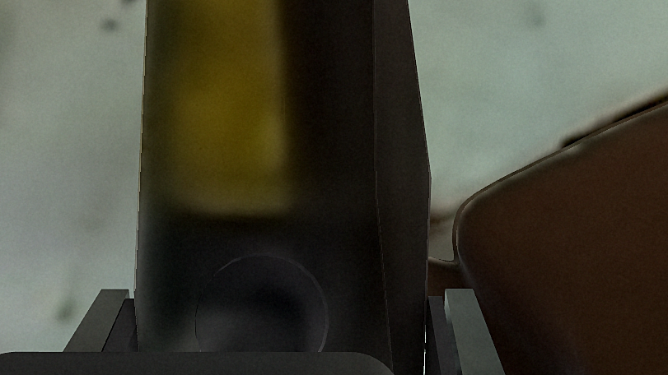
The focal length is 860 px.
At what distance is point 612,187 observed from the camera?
28.0 cm

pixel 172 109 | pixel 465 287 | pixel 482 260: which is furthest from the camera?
pixel 482 260

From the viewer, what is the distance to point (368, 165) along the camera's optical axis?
122 mm

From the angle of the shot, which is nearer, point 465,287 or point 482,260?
point 465,287

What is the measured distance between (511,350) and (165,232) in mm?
151

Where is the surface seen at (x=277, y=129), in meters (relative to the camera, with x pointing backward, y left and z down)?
(-0.121, 0.008, -0.008)

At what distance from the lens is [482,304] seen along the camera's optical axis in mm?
252

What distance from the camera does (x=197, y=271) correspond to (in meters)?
0.12

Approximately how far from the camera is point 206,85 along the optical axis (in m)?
0.12

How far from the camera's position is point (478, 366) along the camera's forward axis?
110 millimetres

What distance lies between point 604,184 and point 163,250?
0.20 meters

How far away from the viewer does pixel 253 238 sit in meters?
0.12

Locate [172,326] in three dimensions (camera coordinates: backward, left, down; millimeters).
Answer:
(-118, 22, 19)

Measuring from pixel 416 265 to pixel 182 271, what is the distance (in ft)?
0.11

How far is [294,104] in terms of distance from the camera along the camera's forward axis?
0.12 m

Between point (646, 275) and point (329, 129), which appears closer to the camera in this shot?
point (329, 129)

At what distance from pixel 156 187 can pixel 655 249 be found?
0.674 ft

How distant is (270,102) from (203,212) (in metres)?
0.02

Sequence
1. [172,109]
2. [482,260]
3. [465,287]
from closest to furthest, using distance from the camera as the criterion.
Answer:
[172,109]
[465,287]
[482,260]

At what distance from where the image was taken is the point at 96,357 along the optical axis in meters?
0.05

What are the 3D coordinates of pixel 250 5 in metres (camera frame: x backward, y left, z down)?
(-0.121, 0.012, -0.026)

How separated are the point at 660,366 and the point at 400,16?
18.5cm
